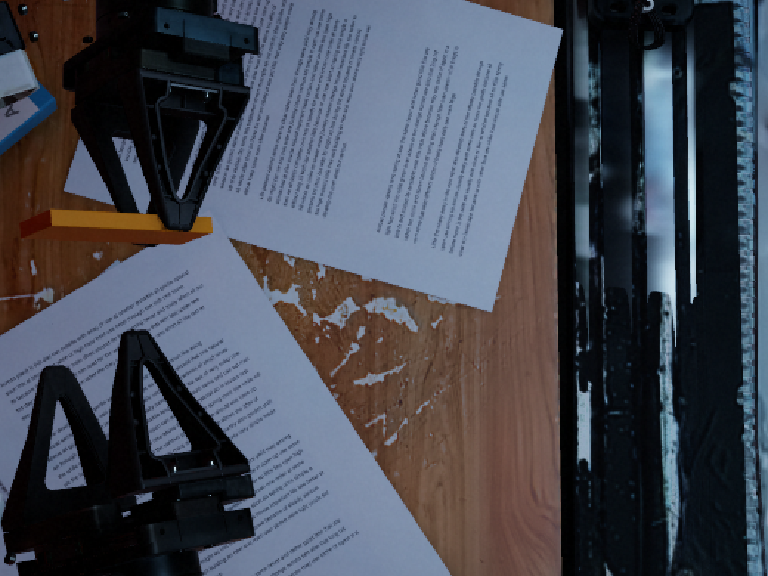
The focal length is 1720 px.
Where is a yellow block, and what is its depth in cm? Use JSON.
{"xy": [118, 222], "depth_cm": 84.5}
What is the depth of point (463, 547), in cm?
112.5
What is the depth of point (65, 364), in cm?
111.8
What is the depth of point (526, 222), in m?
1.171
